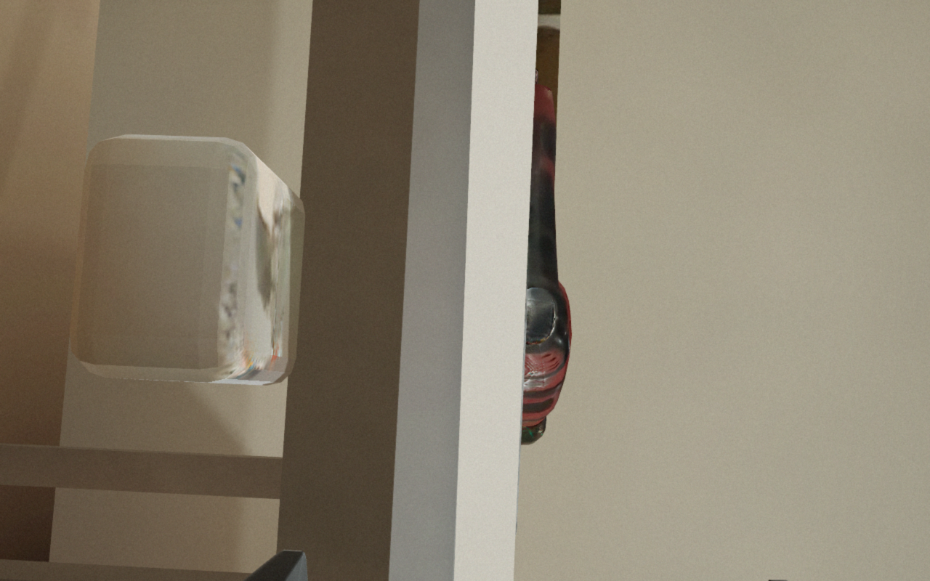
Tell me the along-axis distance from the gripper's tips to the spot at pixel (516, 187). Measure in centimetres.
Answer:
About 15.3 cm.
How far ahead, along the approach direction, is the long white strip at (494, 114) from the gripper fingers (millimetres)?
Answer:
About 159 mm.
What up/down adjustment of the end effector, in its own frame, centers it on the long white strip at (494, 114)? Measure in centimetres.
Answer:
1.9 cm up.
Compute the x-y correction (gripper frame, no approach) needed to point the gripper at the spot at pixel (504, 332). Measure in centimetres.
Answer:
0.7 cm left, 3.6 cm down.
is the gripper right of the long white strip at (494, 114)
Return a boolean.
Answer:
True
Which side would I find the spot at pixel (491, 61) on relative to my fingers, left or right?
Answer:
Left.
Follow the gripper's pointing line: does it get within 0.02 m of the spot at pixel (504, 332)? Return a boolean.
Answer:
False
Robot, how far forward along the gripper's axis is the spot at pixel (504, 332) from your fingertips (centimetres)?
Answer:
About 14.0 cm.
